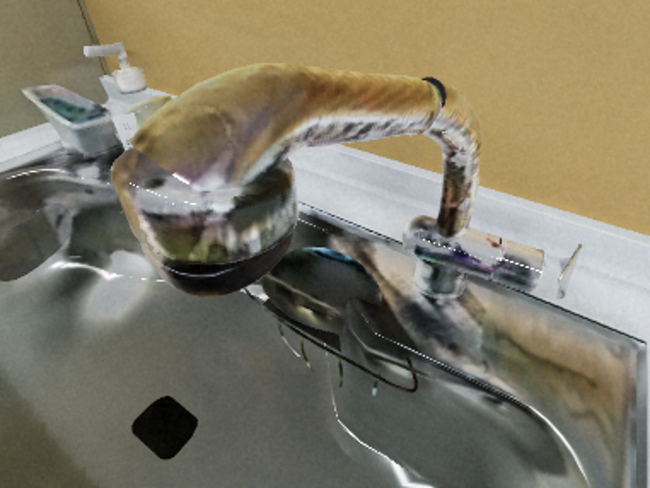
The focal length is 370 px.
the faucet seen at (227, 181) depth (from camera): 11.4 cm
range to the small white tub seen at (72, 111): 62.2 cm
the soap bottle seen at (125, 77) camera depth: 45.1 cm
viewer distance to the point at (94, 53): 42.0 cm
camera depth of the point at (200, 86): 11.8 cm
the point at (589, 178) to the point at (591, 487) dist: 28.1 cm
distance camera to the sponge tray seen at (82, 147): 62.1 cm
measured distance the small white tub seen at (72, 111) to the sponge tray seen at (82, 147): 6.3 cm
